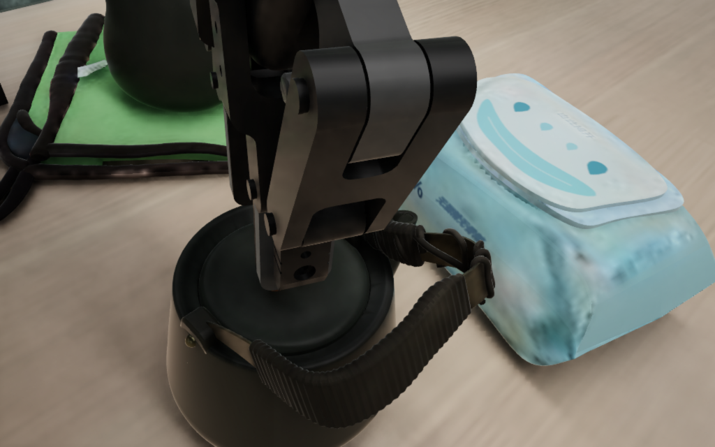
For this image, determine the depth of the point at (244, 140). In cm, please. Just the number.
17.8
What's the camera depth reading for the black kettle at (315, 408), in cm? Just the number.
14.2
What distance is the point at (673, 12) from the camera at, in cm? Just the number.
54.9
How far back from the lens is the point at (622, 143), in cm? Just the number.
28.3
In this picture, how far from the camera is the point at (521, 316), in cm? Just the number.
25.1
